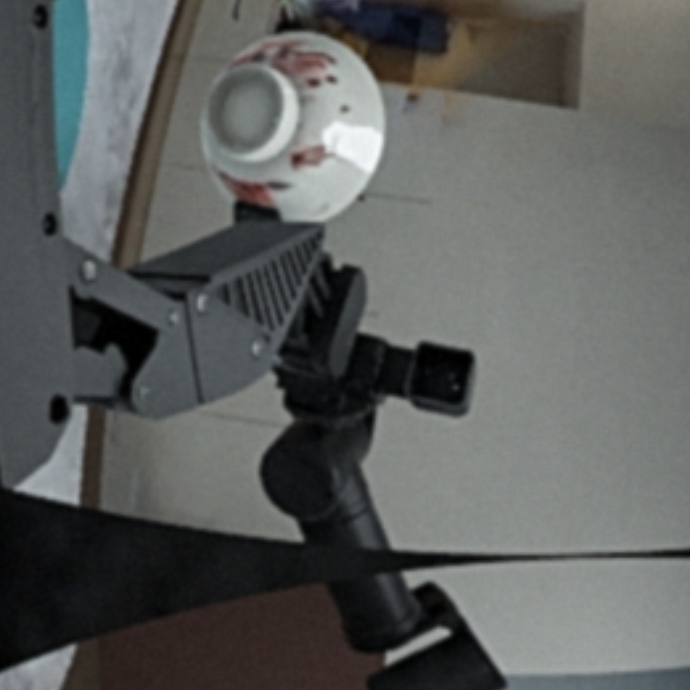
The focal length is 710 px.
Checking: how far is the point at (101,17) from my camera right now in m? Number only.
0.512
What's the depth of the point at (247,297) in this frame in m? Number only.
0.165
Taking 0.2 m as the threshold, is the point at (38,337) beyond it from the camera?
No
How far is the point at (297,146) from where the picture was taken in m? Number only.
0.351
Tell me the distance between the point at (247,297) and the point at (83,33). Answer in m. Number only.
0.363
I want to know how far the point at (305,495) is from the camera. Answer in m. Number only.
0.611
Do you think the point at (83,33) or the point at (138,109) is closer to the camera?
point at (83,33)
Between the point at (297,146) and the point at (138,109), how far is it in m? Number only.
0.359
